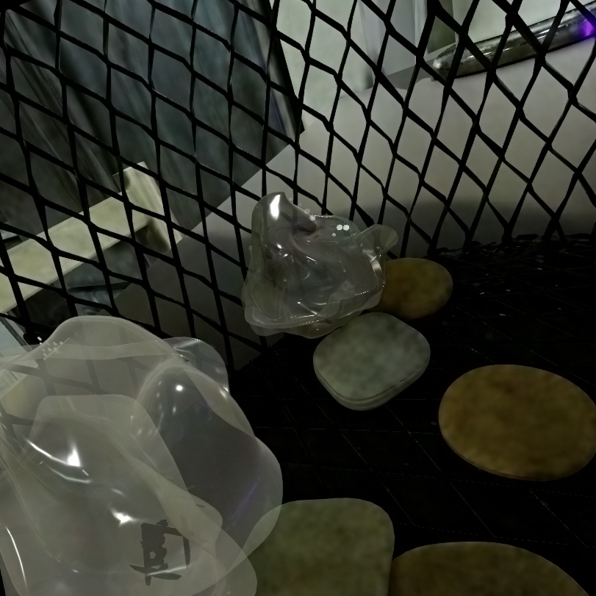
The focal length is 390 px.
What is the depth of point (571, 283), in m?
0.09
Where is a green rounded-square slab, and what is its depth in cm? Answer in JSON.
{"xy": [349, 541], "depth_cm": 5.4}
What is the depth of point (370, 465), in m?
0.07
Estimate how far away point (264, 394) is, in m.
0.10
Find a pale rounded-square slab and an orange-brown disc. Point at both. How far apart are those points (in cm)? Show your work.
Pale rounded-square slab: pixel (375, 371), depth ≈ 8.0 cm
Orange-brown disc: pixel (512, 425), depth ≈ 6.5 cm
Difference in the image plane ≈ 2.0 cm
Depth difference = 8.0 - 6.5 = 1.5 cm
Straight-line distance = sqrt(difference in the image plane^2 + depth difference^2) = sqrt(2.0^2 + 1.5^2) = 2.5 cm
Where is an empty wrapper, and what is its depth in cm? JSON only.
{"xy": [161, 508], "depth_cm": 3.8}
